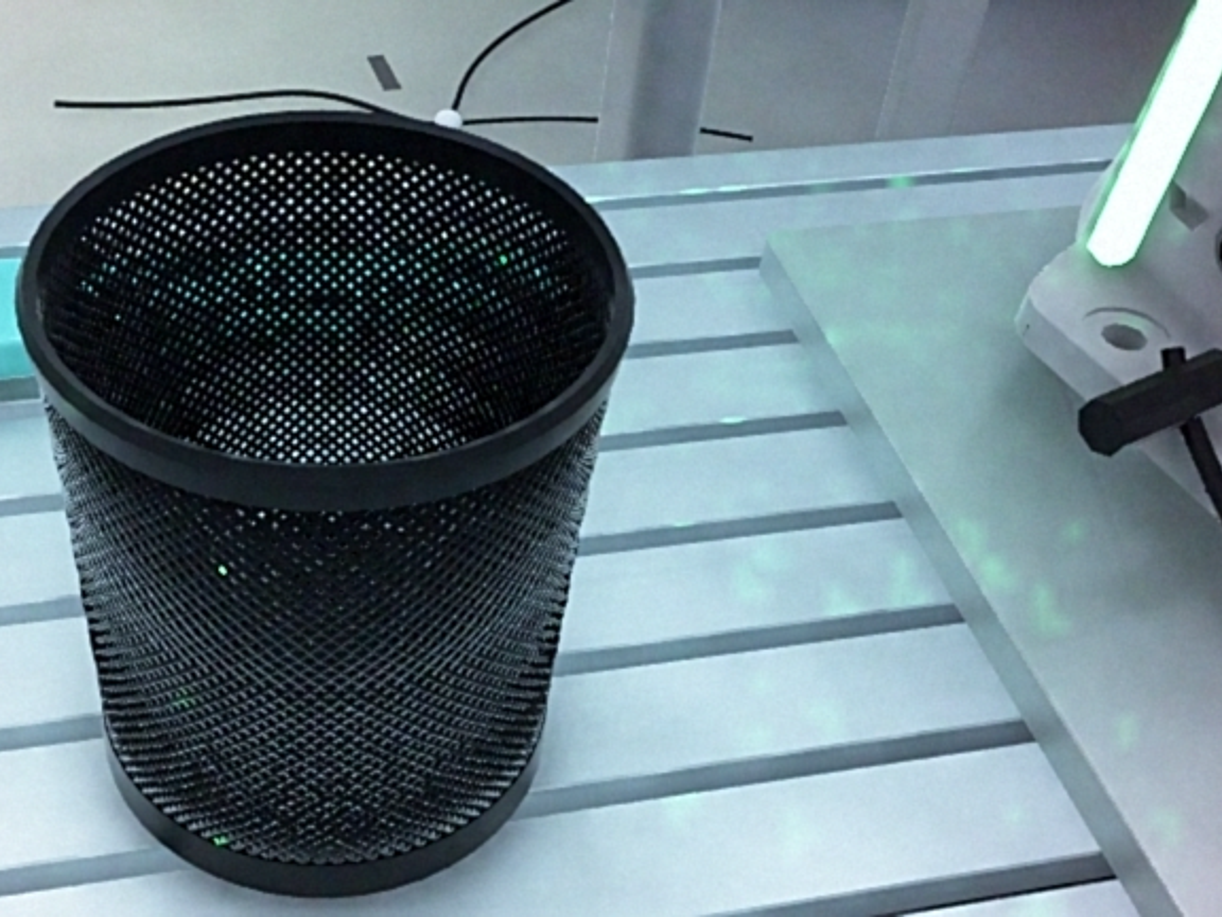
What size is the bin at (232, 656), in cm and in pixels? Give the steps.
Real size ≈ 12.4 cm
Opposite edges: (285, 110), (442, 869)
Size in pixels = √((442 - 285)² + (869 - 110)²) = 775 px
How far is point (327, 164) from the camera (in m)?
0.270
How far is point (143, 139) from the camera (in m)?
1.781
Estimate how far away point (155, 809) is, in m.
0.271
